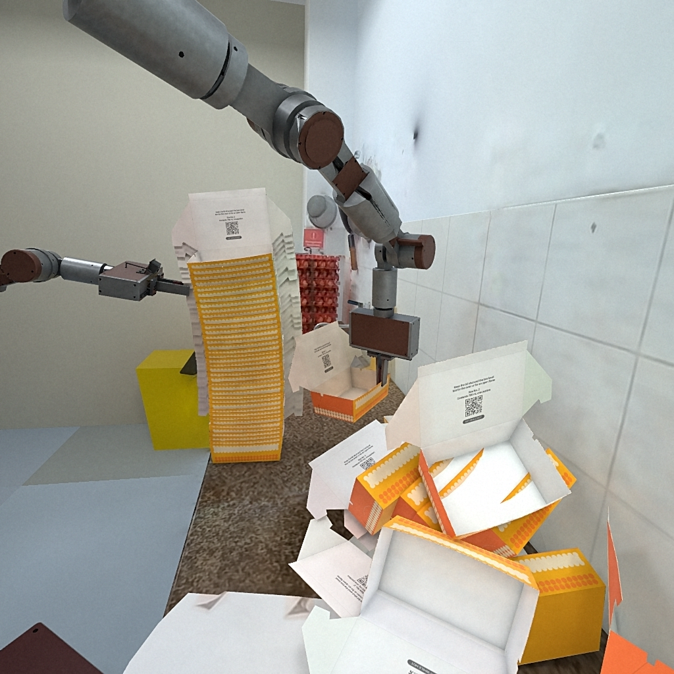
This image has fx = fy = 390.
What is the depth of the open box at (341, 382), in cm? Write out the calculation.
Real size ≈ 22.8 cm
Opposite edges: (296, 337), (369, 410)
Size in the image = √((369 − 296)² + (410 − 337)²) = 103 px
Depth = focal length × real size / size in the image = 390 × 22.8 / 103 = 86.3 cm
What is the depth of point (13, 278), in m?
0.77
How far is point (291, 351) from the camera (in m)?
0.98
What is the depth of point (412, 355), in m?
0.82
